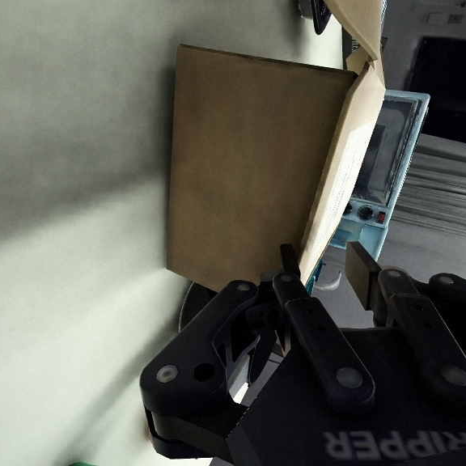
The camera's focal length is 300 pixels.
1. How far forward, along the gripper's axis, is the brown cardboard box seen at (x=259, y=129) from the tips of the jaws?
The along-axis distance from the fingertips to the brown cardboard box seen at (x=259, y=129) works out to 2.3 cm.
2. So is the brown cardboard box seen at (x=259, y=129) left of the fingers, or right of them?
Relative to the gripper, the brown cardboard box seen at (x=259, y=129) is on the left.
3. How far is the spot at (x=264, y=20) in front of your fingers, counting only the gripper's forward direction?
Along the gripper's pointing direction, the spot at (x=264, y=20) lies ahead of the fingertips by 18.6 cm.
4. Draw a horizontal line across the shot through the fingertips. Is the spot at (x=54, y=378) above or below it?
The spot at (x=54, y=378) appears below the fingertips in the shot.
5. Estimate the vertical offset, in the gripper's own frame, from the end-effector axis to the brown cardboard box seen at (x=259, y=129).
From the hand camera's perspective, the brown cardboard box seen at (x=259, y=129) is offset from the gripper centerline by 6.9 cm up.
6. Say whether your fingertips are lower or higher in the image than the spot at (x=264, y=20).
The fingertips are lower in the image.
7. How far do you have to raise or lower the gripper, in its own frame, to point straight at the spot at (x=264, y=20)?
In the tool frame, the vertical correction needed to align with the spot at (x=264, y=20) is 16.2 cm up.
